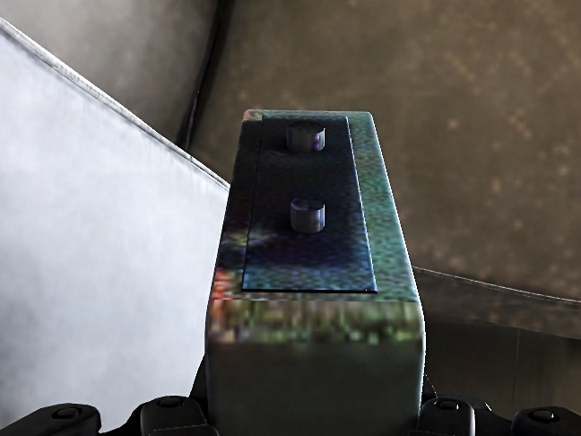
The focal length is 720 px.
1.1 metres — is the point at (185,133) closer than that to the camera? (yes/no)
Yes
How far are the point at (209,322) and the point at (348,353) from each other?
0.027 metres
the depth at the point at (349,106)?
0.513 metres
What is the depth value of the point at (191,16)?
0.517 metres
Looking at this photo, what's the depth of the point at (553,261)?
0.508 metres
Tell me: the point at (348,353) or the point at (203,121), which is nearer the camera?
The point at (348,353)
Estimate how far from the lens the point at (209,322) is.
0.135 metres
